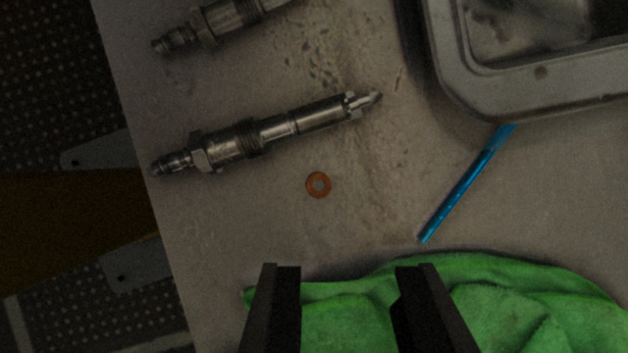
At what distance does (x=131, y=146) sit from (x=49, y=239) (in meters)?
0.565

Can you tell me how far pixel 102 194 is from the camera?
0.675 meters

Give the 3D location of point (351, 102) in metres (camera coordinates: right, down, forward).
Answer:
(0.021, -0.041, 0.199)

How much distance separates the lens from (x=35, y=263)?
482 mm

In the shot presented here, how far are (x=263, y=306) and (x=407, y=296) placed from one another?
0.132 ft

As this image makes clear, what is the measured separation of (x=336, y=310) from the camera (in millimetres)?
208

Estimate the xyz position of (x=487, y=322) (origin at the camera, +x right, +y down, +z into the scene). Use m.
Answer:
(0.093, 0.078, 0.194)

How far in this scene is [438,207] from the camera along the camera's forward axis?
213mm

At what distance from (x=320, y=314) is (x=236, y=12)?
173 mm

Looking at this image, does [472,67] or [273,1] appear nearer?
[472,67]

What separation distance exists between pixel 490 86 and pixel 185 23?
162mm

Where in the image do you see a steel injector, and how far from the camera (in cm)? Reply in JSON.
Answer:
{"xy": [231, 138], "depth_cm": 19.7}

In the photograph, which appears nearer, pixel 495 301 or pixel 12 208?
pixel 495 301

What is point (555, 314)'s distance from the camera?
0.193m

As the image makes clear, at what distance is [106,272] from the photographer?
41.57 inches

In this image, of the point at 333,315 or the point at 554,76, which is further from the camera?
the point at 333,315

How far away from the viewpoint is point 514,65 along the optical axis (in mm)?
185

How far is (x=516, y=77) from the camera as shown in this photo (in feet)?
0.569

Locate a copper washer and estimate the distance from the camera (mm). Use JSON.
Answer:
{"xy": [313, 191], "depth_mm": 214}
